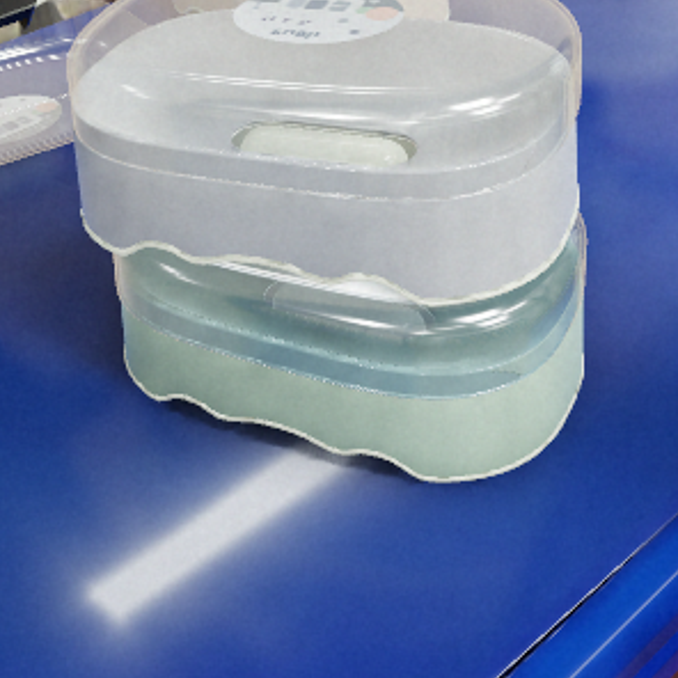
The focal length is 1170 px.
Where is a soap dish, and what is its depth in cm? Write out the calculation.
Position in the image: (472, 262)
Endpoints: (82, 214), (574, 210)
Apparent size = sqrt((574 - 82)**2 + (214 - 210)**2) = 492 px
Actual size ~ 12.8 cm
Depth = focal length * actual size / apparent size = 1170 * 12.8 / 492 = 30.4 cm
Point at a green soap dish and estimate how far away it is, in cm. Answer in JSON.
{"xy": [253, 390], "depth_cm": 31.5}
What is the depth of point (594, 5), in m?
0.543
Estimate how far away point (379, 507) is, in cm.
30.4
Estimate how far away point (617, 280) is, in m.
0.376
